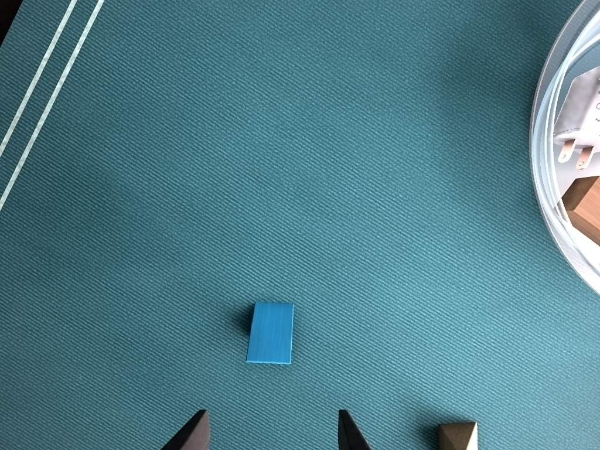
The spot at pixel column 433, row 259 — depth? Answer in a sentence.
I'd estimate 18.1 cm.
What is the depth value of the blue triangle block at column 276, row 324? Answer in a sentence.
That's 17.1 cm.
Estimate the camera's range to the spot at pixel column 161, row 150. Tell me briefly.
17.6 cm, roughly.
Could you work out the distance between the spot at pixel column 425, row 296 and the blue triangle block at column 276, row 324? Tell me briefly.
Roughly 10.6 cm.
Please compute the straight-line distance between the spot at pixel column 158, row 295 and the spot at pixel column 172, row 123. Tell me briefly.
12.0 cm
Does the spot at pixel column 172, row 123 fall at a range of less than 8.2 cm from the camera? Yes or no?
no
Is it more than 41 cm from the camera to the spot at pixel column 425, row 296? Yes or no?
no
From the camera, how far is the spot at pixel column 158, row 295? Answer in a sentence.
The camera is 18.0 cm from the spot at pixel column 158, row 295.
